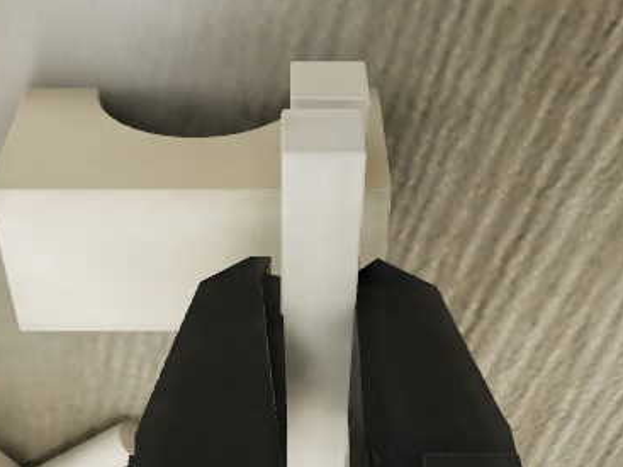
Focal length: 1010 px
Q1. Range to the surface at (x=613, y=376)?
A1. 8.6 in.

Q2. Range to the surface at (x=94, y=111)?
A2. 6.5 in.

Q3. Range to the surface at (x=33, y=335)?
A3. 8.2 in.

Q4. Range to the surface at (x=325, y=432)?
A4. 5.8 in.

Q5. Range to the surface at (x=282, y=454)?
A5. 4.4 in.

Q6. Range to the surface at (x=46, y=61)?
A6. 6.6 in.

